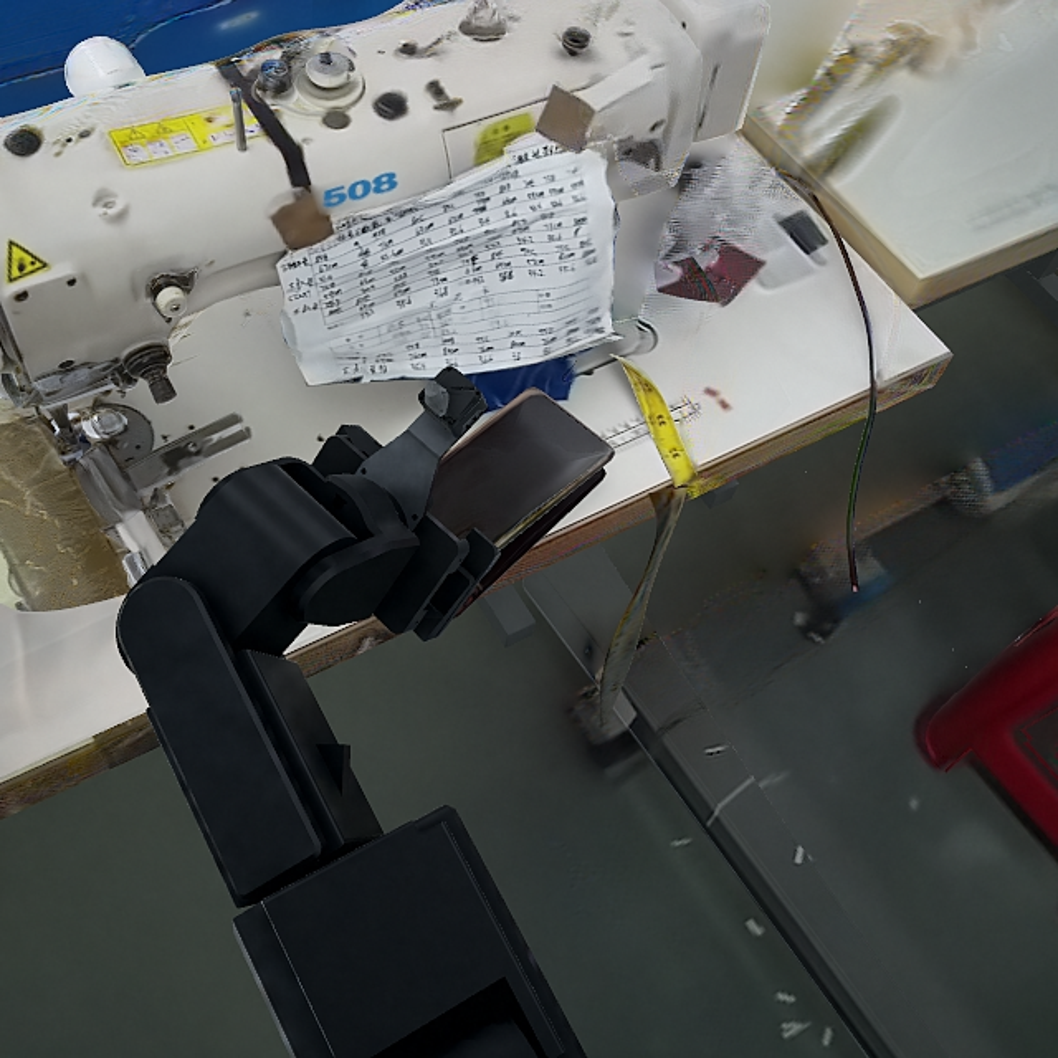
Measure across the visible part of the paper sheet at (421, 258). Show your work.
True size ≈ 21.0 cm
Edge pixels: (284, 300), (614, 201)
Size in the image = √((614 - 284)² + (300 - 201)²) = 345 px
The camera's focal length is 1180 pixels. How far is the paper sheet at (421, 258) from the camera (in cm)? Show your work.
Distance from the camera = focal length · true size / size in the image = 1180 · 21.0 / 345 = 71.8 cm
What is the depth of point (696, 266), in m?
0.867
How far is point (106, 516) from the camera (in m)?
0.765
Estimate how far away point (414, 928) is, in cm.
49.6
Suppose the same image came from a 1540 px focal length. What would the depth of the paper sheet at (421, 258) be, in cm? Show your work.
Distance from the camera = focal length · true size / size in the image = 1540 · 21.0 / 345 = 93.7 cm
